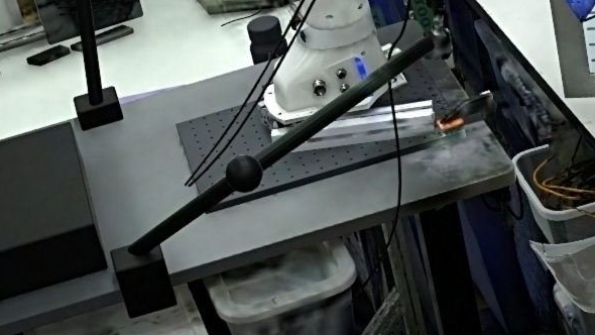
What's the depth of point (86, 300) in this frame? It's 2.87 meters away.
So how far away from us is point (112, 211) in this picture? I'd estimate 3.08 meters.
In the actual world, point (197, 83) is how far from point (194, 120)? It comes to 0.16 meters.
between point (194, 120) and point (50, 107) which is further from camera Point (50, 107) is the farther one.
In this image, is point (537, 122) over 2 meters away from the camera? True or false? true
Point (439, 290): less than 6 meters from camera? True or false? true
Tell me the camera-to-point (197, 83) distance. 3.41 meters.
